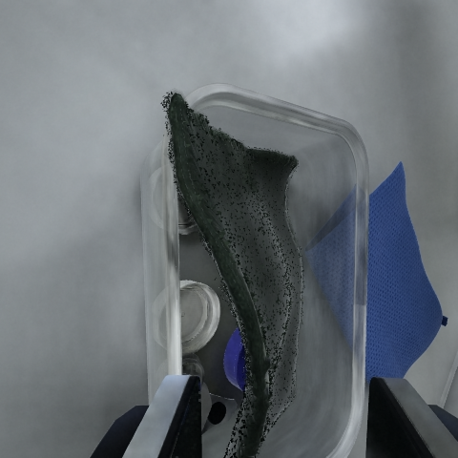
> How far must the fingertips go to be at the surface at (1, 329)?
10.0cm.
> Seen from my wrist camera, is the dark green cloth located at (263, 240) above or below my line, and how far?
Up: 3.1cm.
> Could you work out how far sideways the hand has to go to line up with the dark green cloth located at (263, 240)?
Left: 0.4cm.
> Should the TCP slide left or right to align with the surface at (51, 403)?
Left.
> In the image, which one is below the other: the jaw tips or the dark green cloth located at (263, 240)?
The jaw tips.
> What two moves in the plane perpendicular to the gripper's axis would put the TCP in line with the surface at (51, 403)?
Left: 8.3cm / down: 3.0cm.
